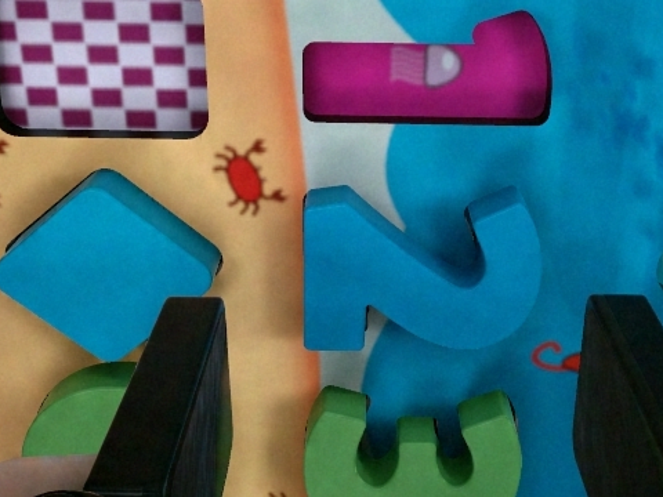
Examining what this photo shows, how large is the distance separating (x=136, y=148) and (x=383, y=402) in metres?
0.062

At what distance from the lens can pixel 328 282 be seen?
14.8 centimetres

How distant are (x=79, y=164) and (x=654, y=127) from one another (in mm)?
91

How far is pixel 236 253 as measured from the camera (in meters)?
0.155

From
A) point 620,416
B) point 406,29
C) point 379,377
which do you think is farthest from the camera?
point 379,377

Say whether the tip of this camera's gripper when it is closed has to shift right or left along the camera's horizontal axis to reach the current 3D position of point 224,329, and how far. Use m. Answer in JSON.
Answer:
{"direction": "left", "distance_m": 0.022}

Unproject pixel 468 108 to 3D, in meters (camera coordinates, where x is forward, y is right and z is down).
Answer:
(0.149, 0.022, -0.023)

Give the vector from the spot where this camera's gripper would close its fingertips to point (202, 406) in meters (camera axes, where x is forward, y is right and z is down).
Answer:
(-0.021, -0.022, 0.002)

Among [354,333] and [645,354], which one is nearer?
[645,354]

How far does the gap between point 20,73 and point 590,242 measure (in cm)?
9.6

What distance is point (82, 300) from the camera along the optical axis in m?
0.150

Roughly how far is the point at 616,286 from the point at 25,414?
0.107 m

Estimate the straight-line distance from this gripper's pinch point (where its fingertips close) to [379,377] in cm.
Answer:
4.6

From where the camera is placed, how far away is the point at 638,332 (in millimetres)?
102

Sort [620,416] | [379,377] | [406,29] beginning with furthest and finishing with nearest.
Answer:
[379,377] → [406,29] → [620,416]

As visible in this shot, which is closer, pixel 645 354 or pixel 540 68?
pixel 645 354

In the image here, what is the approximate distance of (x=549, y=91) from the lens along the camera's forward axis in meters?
0.145

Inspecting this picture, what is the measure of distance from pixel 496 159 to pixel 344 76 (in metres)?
0.027

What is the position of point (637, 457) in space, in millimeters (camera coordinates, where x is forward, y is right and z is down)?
(91, 30, 21)

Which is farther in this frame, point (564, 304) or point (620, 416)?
point (564, 304)

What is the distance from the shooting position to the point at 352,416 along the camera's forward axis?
0.159 metres

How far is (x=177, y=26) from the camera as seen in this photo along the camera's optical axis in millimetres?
146

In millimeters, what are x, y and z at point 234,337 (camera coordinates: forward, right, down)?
(162, -17, 15)

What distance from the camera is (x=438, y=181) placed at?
0.149m

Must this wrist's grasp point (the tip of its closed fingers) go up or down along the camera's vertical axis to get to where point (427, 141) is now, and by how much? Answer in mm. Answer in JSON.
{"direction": "up", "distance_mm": 32}

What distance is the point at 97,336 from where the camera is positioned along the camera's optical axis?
15.3 centimetres

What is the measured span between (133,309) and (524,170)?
67mm
